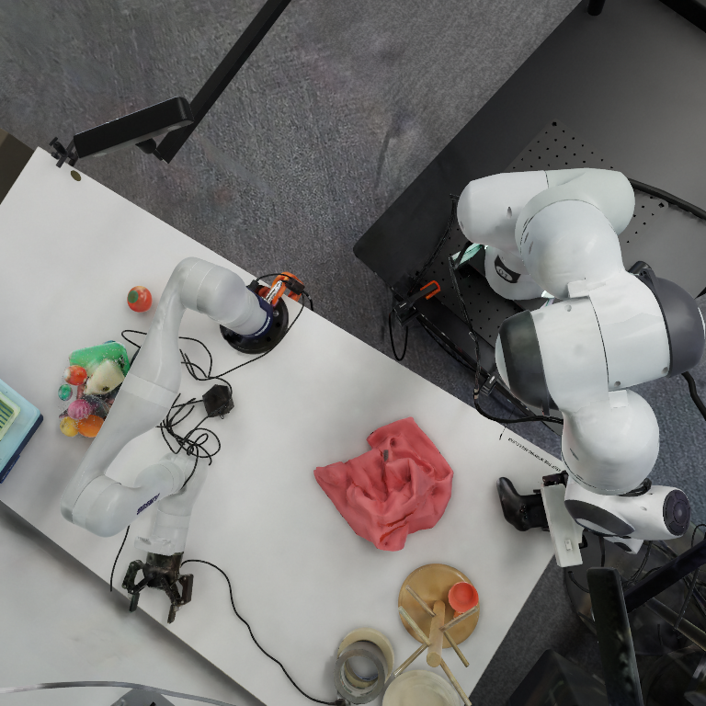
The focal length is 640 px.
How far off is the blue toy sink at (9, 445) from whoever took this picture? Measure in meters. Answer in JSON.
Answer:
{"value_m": 1.40}
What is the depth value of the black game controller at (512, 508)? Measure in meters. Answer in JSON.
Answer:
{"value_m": 1.27}
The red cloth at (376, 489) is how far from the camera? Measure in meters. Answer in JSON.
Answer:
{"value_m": 1.31}
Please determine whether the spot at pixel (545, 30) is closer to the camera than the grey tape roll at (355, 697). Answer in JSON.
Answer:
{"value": false}
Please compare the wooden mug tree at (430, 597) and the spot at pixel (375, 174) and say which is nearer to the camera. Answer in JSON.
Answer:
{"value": "wooden mug tree at (430, 597)"}
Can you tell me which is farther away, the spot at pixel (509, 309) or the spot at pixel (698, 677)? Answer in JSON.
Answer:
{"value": "spot at pixel (698, 677)"}
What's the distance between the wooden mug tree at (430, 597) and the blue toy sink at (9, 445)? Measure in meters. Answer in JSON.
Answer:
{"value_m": 0.97}
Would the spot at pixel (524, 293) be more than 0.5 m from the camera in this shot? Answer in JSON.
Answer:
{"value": true}
